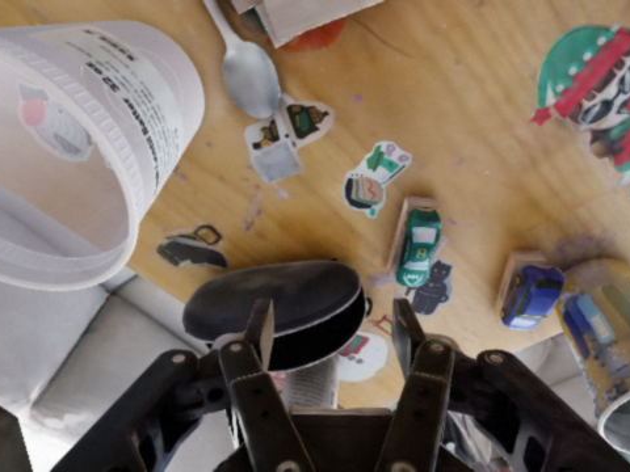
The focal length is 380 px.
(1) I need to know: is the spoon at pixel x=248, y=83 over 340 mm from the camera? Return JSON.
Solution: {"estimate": false}
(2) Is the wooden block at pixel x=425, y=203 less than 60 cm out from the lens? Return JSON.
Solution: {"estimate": true}
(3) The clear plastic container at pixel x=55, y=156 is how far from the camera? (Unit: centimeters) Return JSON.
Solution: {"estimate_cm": 24.1}
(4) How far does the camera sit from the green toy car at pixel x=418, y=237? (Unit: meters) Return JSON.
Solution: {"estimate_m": 0.284}
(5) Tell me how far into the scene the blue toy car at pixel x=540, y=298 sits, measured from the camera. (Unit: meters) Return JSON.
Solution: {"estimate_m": 0.302}
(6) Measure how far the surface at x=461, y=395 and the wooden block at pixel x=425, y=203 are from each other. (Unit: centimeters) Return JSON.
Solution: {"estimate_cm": 18.3}
